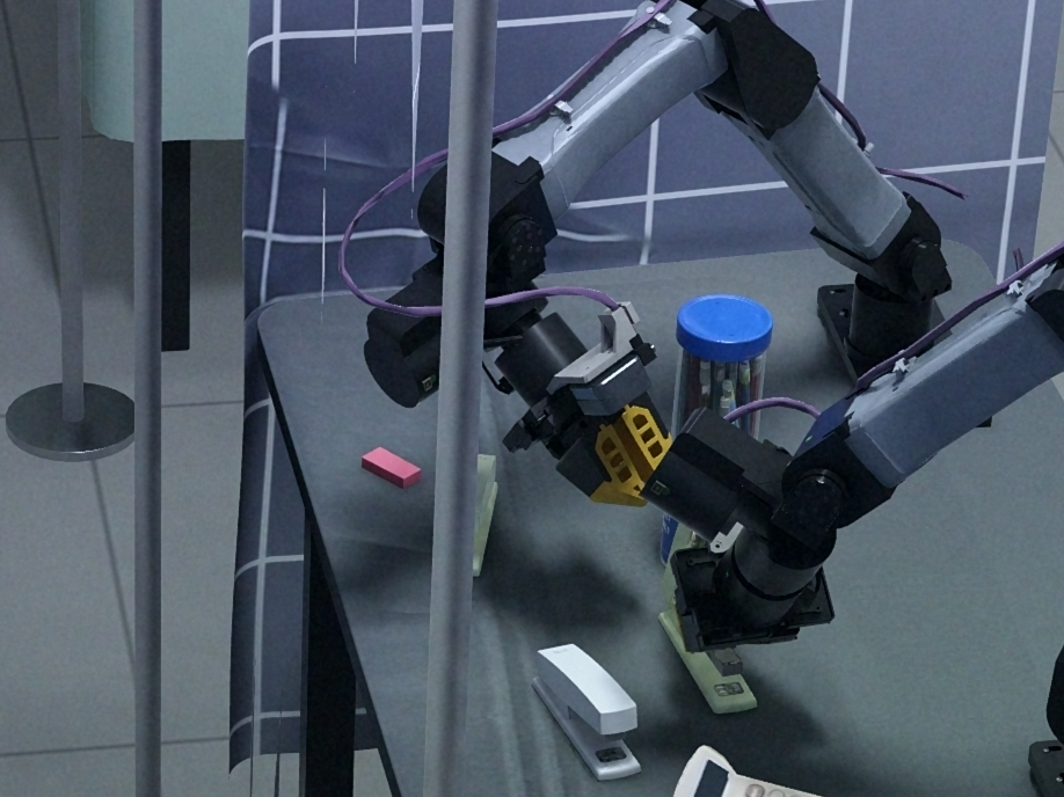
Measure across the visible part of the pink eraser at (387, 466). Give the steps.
Physical size ~ 4.5 cm
Opposite edges: (366, 455), (417, 481)
Size in pixels = sqrt((417 - 366)**2 + (481 - 455)**2) = 57 px
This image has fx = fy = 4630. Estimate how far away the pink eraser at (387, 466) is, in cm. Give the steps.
Depth = focal length * physical size / size in pixels = 4630 * 4.5 / 57 = 365.5 cm
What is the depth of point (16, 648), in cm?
448.6
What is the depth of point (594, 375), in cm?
312.9
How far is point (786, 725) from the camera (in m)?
3.188
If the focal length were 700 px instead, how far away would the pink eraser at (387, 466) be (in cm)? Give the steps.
Depth = focal length * physical size / size in pixels = 700 * 4.5 / 57 = 55.3 cm
